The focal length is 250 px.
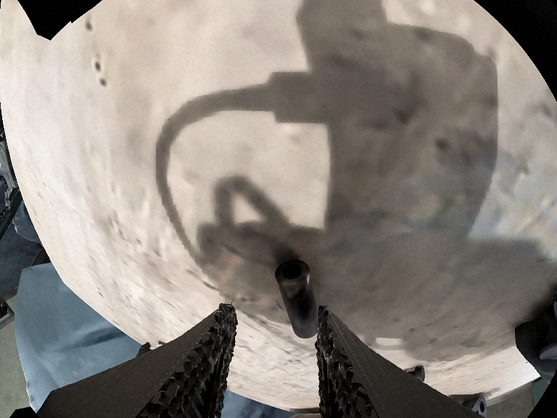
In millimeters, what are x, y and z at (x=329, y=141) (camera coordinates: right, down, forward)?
(14, -19, 67)

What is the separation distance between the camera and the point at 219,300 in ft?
0.438

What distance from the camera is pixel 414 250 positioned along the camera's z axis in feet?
0.258

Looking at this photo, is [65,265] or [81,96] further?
[65,265]

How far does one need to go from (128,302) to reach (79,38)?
0.223m

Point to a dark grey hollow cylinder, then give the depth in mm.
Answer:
(293, 271), 96 mm

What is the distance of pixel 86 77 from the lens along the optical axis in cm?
7.3

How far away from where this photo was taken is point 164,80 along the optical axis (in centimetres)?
6.8

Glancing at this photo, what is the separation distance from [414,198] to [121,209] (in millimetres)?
133

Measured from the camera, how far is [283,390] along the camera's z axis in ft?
0.747

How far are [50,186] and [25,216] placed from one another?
170.5 centimetres

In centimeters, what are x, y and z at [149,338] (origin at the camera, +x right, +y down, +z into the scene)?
(-16.9, 16.9, 26.0)

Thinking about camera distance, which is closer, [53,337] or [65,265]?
[65,265]

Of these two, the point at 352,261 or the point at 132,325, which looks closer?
the point at 352,261

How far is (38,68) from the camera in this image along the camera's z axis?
0.245 ft

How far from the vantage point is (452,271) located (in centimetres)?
7.9

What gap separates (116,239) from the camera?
0.133 meters

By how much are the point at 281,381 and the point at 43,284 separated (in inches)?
39.77
